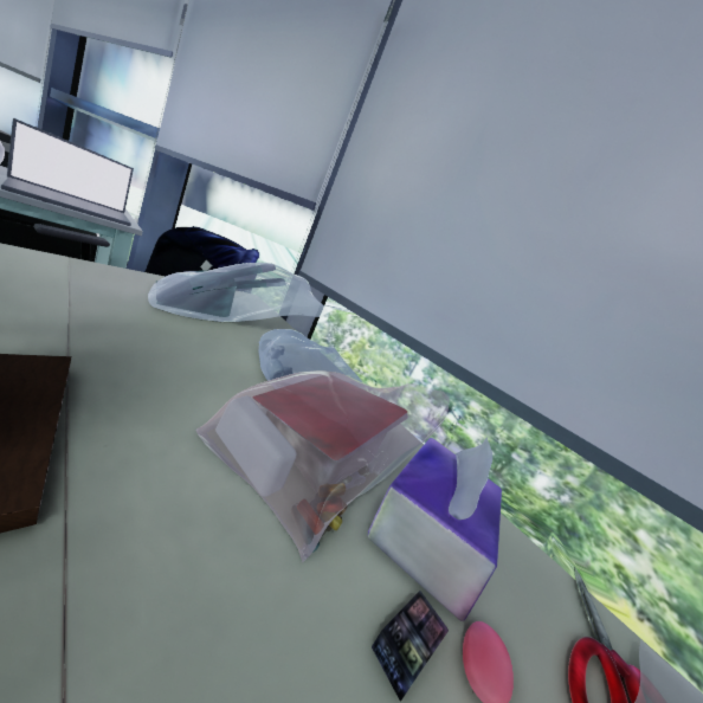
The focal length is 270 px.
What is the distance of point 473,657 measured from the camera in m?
0.21

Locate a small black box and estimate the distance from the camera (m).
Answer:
(408, 658), 0.195 m

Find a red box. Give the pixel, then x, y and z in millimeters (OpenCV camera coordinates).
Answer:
(285, 439), at (-54, 71, 255)

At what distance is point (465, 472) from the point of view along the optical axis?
0.899 feet

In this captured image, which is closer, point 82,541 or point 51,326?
point 82,541

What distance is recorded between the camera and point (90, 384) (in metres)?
0.31

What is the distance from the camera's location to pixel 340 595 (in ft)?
0.75

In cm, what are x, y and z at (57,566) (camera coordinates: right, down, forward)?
(-17.0, 12.1, 18.7)

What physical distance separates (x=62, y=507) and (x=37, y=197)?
1362 mm

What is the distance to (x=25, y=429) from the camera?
230mm

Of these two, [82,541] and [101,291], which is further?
[101,291]

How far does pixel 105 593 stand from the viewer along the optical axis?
18.5 cm

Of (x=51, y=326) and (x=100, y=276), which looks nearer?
(x=51, y=326)

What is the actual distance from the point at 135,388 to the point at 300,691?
0.30 meters

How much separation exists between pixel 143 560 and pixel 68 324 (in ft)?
1.14

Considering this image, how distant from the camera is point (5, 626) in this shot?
0.16 metres

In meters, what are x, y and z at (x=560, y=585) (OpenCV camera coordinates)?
(0.235, 0.250, 0.317)

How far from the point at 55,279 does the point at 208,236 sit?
939 millimetres

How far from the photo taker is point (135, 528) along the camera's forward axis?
217 millimetres
